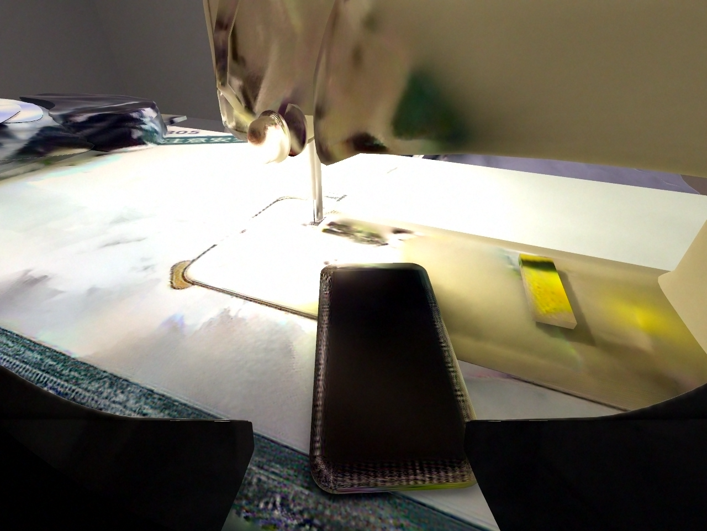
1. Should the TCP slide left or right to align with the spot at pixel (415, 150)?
Right, judging by the image.
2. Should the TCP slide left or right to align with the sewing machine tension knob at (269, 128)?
Left, judging by the image.
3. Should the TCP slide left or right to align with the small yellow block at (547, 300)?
Right, judging by the image.
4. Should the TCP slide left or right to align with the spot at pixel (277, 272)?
Left, judging by the image.
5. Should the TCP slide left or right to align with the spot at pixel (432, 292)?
Right, judging by the image.
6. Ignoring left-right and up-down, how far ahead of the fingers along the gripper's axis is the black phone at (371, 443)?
3.3 centimeters forward.
